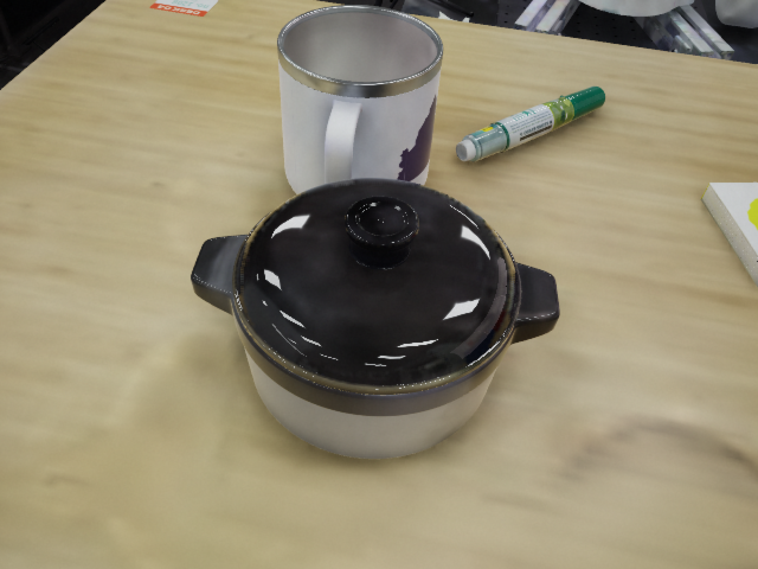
the black pot lid at 329,269 or the white drink container at 385,122 in front: The black pot lid.
depth at the green marker at 528,125: 45.1 centimeters.
the black pot lid at 329,269 grip opening: 12.0 centimeters.
